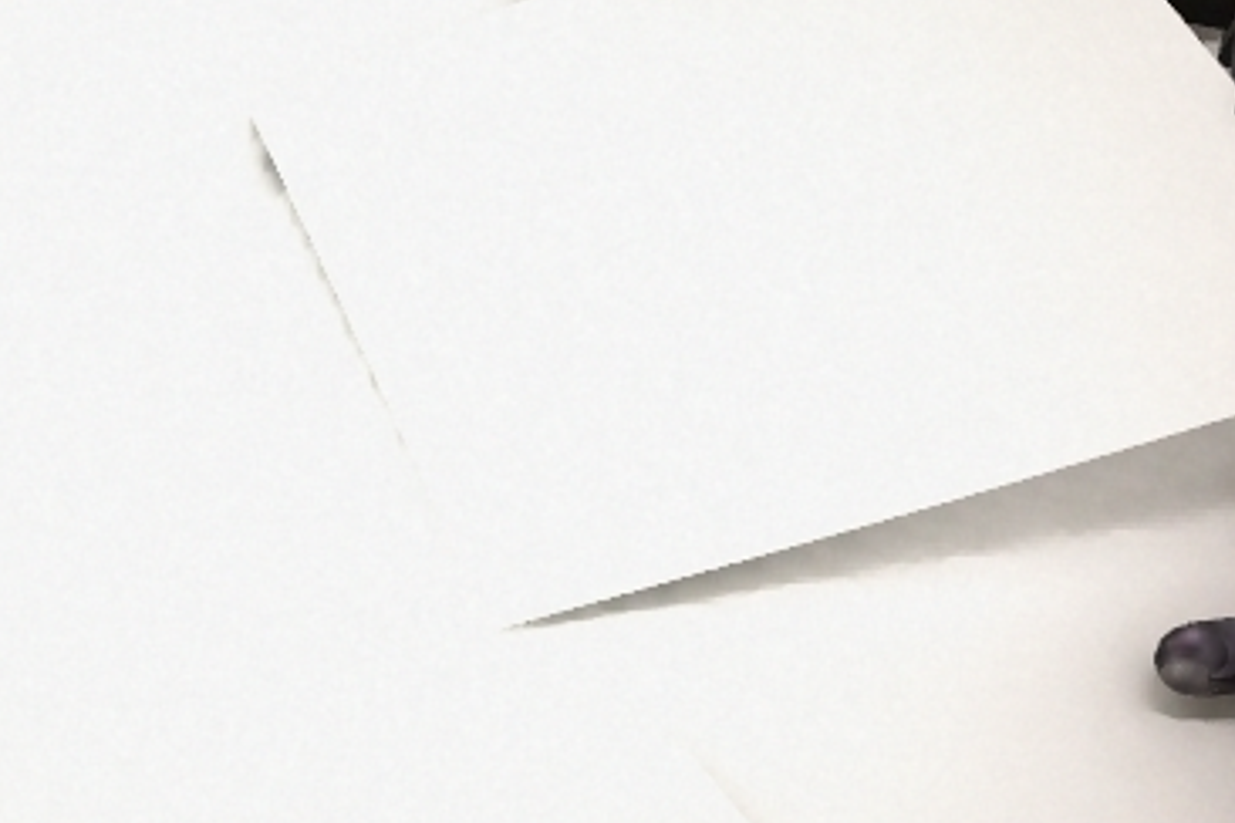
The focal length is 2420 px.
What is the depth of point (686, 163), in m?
0.733
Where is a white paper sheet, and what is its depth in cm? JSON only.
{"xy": [561, 217], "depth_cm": 72.7}
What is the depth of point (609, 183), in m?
0.731
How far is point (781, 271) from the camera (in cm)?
71.4
